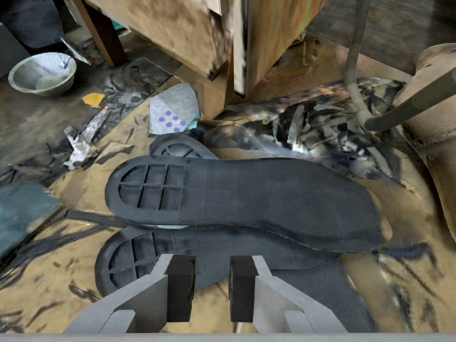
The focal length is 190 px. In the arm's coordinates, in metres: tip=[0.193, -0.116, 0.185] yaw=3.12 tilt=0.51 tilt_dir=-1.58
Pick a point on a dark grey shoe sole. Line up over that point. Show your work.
Dark grey shoe sole: at (147, 181)
Going straight down, the gripper lands at: (212, 265)
Gap right in the picture ~ -0.069 m
Gap up in the picture ~ 0.073 m
Picture right, in the arm's axes = (cos(yaw), sin(yaw)) = (cos(3.12), sin(3.12)) = (-1.000, 0.022)
Picture up, in the arm's axes = (-sin(yaw), cos(yaw)) = (-0.022, -1.000)
Move = gap right * picture right + gap up * picture up = -0.069 * (-1.000, 0.022) + 0.073 * (-0.022, -1.000) = (0.067, -0.075) m
Goal = tip + move = (0.193, -0.116) + (0.067, -0.075) = (0.260, -0.191) m
Distance to move = sqrt(0.067**2 + (-0.075)**2) = 0.101 m
Lined up before moving (within 0.02 m)? 0.101 >= 0.02, so no
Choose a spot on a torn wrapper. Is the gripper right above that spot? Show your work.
Torn wrapper: at (76, 157)
Going straight down, the gripper lands at: (212, 265)
Gap right in the picture ~ -0.172 m
Gap up in the picture ~ 0.113 m
Picture right, in the arm's axes = (cos(yaw), sin(yaw)) = (cos(3.12), sin(3.12)) = (-1.000, 0.022)
Picture up, in the arm's axes = (-sin(yaw), cos(yaw)) = (-0.022, -1.000)
Move = gap right * picture right + gap up * picture up = -0.172 * (-1.000, 0.022) + 0.113 * (-0.022, -1.000) = (0.170, -0.117) m
Goal = tip + move = (0.193, -0.116) + (0.170, -0.117) = (0.363, -0.233) m
Distance to move = sqrt(0.170**2 + (-0.117)**2) = 0.206 m
Lined up (within 0.02 m)? 0.206 >= 0.02, so no
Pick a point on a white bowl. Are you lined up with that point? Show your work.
White bowl: at (57, 74)
Going straight down, the gripper lands at: (212, 265)
Gap right in the picture ~ -0.253 m
Gap up in the picture ~ 0.258 m
Picture right, in the arm's axes = (cos(yaw), sin(yaw)) = (cos(3.12), sin(3.12)) = (-1.000, 0.022)
Picture up, in the arm's axes = (-sin(yaw), cos(yaw)) = (-0.022, -1.000)
Move = gap right * picture right + gap up * picture up = -0.253 * (-1.000, 0.022) + 0.258 * (-0.022, -1.000) = (0.247, -0.264) m
Goal = tip + move = (0.193, -0.116) + (0.247, -0.264) = (0.440, -0.380) m
Distance to move = sqrt(0.247**2 + (-0.264)**2) = 0.362 m
Lined up (within 0.02 m)? 0.362 >= 0.02, so no
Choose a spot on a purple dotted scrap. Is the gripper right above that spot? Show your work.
Purple dotted scrap: at (166, 117)
Going straight down, the gripper lands at: (212, 265)
Gap right in the picture ~ -0.073 m
Gap up in the picture ~ 0.182 m
Picture right, in the arm's axes = (cos(yaw), sin(yaw)) = (cos(3.12), sin(3.12)) = (-1.000, 0.022)
Picture up, in the arm's axes = (-sin(yaw), cos(yaw)) = (-0.022, -1.000)
Move = gap right * picture right + gap up * picture up = -0.073 * (-1.000, 0.022) + 0.182 * (-0.022, -1.000) = (0.069, -0.184) m
Goal = tip + move = (0.193, -0.116) + (0.069, -0.184) = (0.262, -0.300) m
Distance to move = sqrt(0.069**2 + (-0.184)**2) = 0.197 m
Lined up (within 0.02 m)? 0.197 >= 0.02, so no
